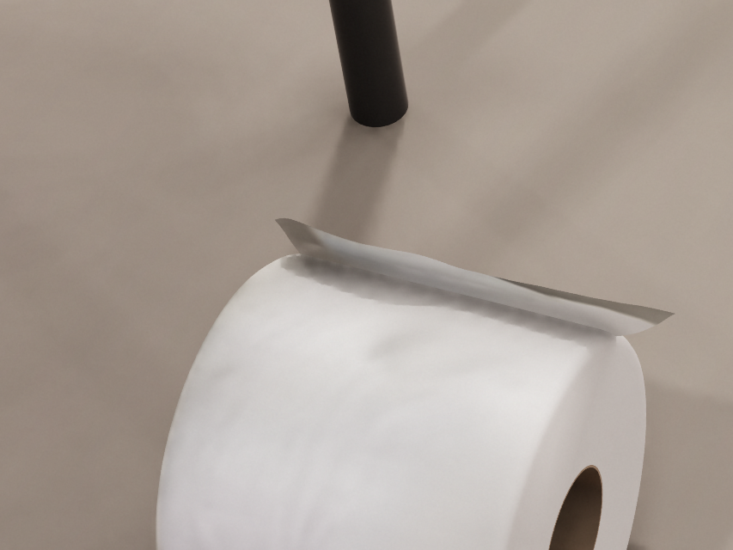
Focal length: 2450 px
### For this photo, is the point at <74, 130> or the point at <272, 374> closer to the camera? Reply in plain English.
Between the point at <74, 130> and the point at <272, 374>, the one more in the foreground is the point at <272, 374>.

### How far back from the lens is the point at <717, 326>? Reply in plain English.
The point at <717, 326> has a depth from the camera of 31.8 inches.

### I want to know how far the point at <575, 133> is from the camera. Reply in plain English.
Judging by eye, the point at <575, 133> is 34.8 inches from the camera.

